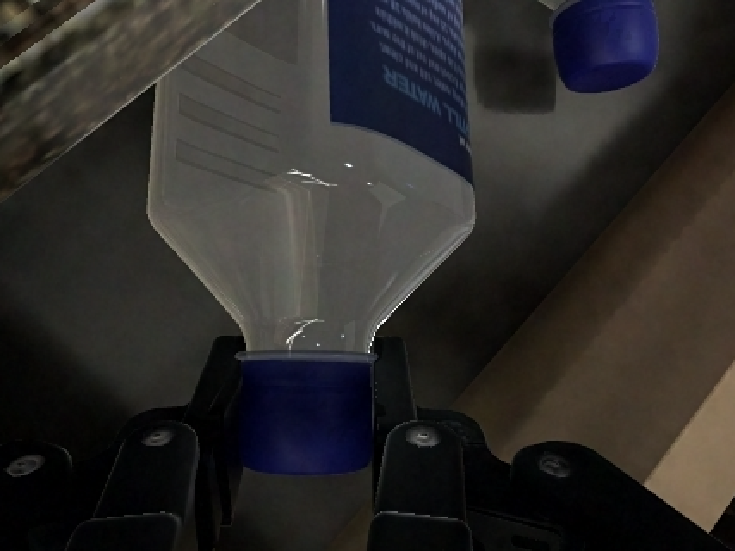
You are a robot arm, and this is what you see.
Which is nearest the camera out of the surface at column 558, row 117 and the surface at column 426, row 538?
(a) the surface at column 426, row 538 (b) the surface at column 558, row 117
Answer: a
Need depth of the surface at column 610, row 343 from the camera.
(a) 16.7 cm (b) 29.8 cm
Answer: a
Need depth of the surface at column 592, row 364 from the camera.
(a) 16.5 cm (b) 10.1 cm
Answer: a
